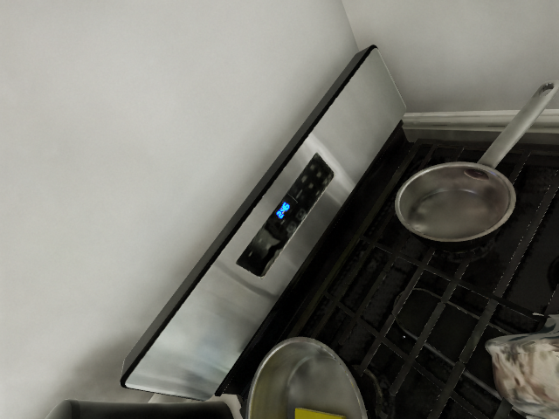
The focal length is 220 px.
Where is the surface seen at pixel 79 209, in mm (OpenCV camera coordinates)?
(-316, -1, 346)

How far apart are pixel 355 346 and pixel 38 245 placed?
1.915ft

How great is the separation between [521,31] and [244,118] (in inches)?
19.44

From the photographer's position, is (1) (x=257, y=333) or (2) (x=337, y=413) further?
(1) (x=257, y=333)

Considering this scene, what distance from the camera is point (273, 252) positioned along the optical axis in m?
0.419

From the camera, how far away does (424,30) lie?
0.445 metres

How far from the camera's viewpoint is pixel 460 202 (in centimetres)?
41.0

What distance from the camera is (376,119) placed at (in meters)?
0.473

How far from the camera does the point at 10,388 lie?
367 millimetres

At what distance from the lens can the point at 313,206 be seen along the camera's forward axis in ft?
1.447

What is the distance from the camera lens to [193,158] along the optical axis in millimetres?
419

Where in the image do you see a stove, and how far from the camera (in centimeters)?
(479, 330), 31.8 centimeters

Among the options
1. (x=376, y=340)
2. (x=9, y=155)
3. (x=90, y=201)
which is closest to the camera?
(x=9, y=155)

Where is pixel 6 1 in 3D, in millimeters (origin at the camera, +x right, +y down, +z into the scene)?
(-313, -239, 251)

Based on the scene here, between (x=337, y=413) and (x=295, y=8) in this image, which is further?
(x=295, y=8)

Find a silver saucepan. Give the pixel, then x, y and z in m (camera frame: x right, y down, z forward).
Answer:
(454, 199), at (0.335, -0.019, 0.419)

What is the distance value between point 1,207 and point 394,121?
0.699 metres

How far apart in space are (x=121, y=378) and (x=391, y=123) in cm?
69.2

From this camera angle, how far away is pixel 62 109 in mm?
302
